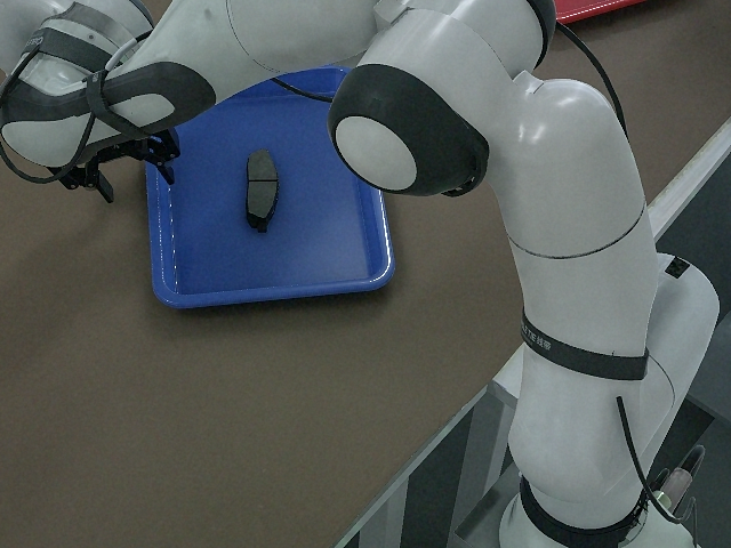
I want to know how far point (367, 501) is from point (244, 121). (in meters) Answer: 0.5 metres
depth of point (244, 121)
(in meters) Answer: 1.6 metres
What's the z-distance of point (150, 510) from the camera? (in meters) Answer: 1.3 metres
How much distance lies between point (426, 72) and point (103, 127), point to point? (in meters) Answer: 0.3 metres
Can you tell how far point (426, 72) is from the camera? (in meters) Answer: 1.0 metres
Judging from the image, how far is point (491, 412) from point (150, 510)? (in meters) Answer: 0.5 metres
I want to know how far point (367, 501) is from the camera. (in meters) Answer: 1.3 metres
From where this photo was taken, how far away is point (359, 474)? (in meters) Answer: 1.4 metres
